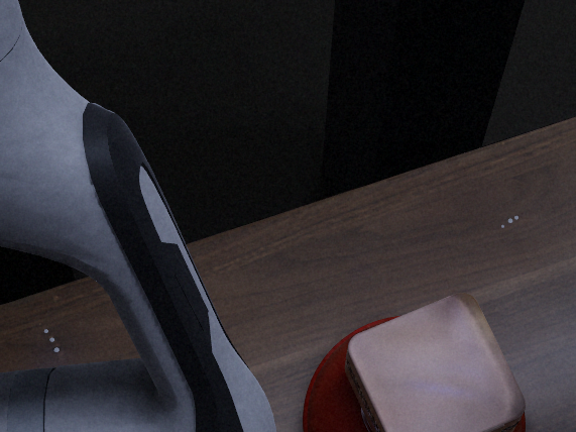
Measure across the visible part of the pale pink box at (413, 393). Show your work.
Physical size ~ 10.5 cm
Endpoints: (365, 416), (502, 353)
Apparent size = sqrt((502 - 365)**2 + (416 - 353)**2) = 151 px
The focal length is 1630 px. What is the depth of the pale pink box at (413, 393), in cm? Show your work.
Depth = focal length * physical size / apparent size = 1630 * 10.5 / 151 = 113.3 cm
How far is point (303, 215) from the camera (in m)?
1.246
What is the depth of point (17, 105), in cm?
70.1
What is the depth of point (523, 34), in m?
2.278
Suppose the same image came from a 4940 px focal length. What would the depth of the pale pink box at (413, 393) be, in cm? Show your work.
Depth = focal length * physical size / apparent size = 4940 * 10.5 / 151 = 343.5 cm
